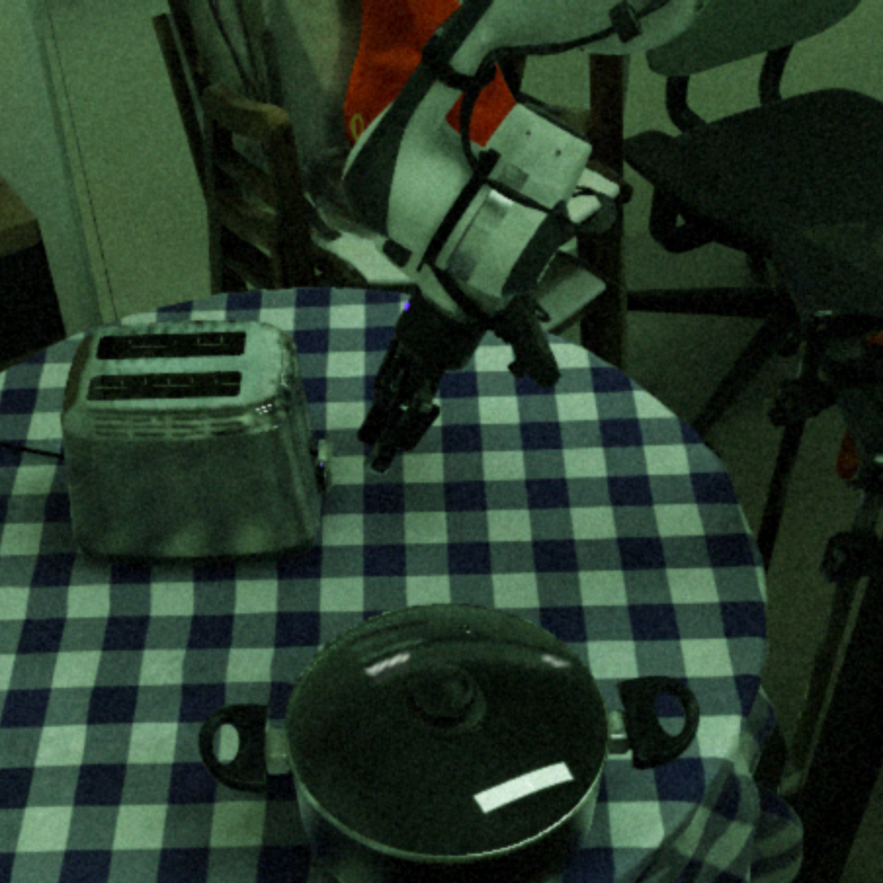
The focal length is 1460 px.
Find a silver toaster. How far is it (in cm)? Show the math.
Location: (243, 458)
Opposite edges: (63, 443), (329, 443)
Span in the image = 329 - 63 = 266 px
Actual span ~ 25.5 cm
Depth = focal length * actual span / span in the image = 1460 * 25.5 / 266 = 140.0 cm
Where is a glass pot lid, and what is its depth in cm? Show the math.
Location: (467, 719)
Opposite edges: (285, 733), (609, 733)
Span in the image = 609 - 285 = 324 px
Actual span ~ 24.4 cm
Depth = focal length * actual span / span in the image = 1460 * 24.4 / 324 = 110.0 cm
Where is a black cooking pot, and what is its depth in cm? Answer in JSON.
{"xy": [379, 870], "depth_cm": 107.3}
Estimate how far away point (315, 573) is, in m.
1.389
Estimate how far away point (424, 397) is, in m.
1.295
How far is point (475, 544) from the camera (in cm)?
140.0
